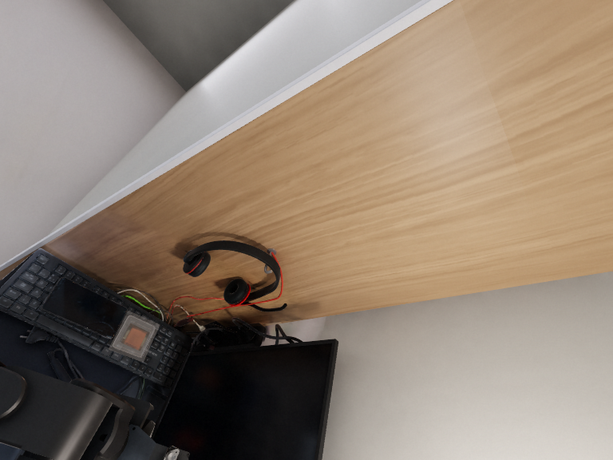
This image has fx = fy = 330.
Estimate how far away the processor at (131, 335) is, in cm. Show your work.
Real size ≈ 8.3 cm
Edges: (118, 329), (150, 344)
Size in the image = √((150 - 118)² + (344 - 329)²) = 35 px
Depth = focal length × real size / size in the image = 330 × 8.3 / 35 = 78.3 cm
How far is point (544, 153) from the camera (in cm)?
37.0
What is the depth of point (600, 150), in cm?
35.4
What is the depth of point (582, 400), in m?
0.407
